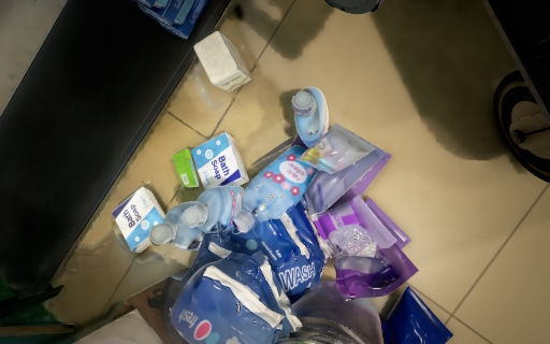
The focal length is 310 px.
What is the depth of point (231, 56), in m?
0.54
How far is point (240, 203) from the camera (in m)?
0.57
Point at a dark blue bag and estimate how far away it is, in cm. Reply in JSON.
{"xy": [212, 291], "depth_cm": 38.4}
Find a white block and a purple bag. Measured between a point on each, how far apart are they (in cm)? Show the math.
White block: pixel (222, 74), depth ≈ 53.9 cm
Purple bag: pixel (363, 273), depth ≈ 45.4 cm
Gap across the image ≈ 39.0 cm
Depth gap = 53.9 - 45.4 = 8.5 cm
Total distance = √(gap across the image² + depth gap²) = √(39.0² + 8.5²) = 39.9 cm
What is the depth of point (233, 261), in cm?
42.7
